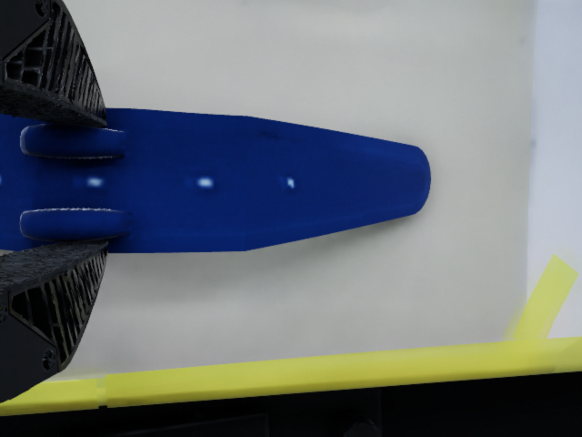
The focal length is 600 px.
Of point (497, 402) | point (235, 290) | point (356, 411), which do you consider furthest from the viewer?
point (497, 402)

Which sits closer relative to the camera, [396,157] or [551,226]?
[396,157]

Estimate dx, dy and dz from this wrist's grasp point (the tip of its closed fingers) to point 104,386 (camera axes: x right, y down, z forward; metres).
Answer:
(-0.020, 0.087, 0.073)

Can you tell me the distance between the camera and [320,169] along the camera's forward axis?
0.231m

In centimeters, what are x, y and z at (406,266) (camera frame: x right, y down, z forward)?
(5.9, 2.4, 30.9)

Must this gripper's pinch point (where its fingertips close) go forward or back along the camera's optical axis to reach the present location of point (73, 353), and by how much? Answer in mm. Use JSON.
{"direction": "back", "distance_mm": 38}

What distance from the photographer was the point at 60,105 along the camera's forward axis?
0.152 meters

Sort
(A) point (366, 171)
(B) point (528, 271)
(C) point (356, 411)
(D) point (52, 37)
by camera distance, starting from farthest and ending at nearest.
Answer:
(C) point (356, 411), (B) point (528, 271), (A) point (366, 171), (D) point (52, 37)

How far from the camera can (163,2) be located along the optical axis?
26.9cm

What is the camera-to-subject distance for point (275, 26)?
0.283 m

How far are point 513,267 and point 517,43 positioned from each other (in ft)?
0.390

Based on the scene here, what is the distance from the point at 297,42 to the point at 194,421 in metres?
0.563

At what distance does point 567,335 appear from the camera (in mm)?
339

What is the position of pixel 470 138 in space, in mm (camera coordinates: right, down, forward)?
(94, -41, 315)

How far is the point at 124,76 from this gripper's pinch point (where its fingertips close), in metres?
0.085

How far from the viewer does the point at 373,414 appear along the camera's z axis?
2.694ft

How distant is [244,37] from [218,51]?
14 millimetres

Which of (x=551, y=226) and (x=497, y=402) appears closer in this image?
(x=551, y=226)

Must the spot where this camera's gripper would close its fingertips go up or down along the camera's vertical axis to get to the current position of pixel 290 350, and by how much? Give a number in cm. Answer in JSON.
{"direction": "down", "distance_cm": 7.6}

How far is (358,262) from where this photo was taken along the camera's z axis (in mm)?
302

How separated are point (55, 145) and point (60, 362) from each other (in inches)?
2.57

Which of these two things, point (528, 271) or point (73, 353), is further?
point (528, 271)

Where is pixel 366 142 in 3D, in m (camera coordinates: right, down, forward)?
(0.032, -0.032, 0.256)

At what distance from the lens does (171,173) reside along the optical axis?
197mm

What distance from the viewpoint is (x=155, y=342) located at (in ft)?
0.908

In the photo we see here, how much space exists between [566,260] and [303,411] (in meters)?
0.530

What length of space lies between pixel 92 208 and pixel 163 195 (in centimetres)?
2.3
